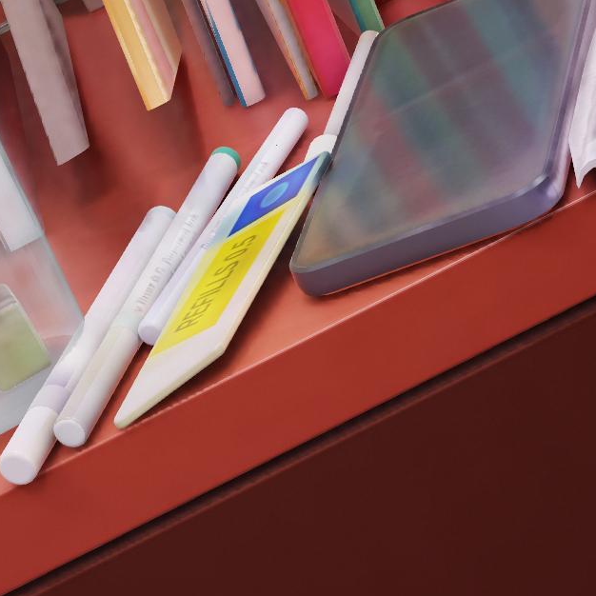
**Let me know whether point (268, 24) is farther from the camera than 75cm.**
Yes.

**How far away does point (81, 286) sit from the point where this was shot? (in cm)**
89.4cm.

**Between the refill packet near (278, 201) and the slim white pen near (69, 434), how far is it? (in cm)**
9.6cm.

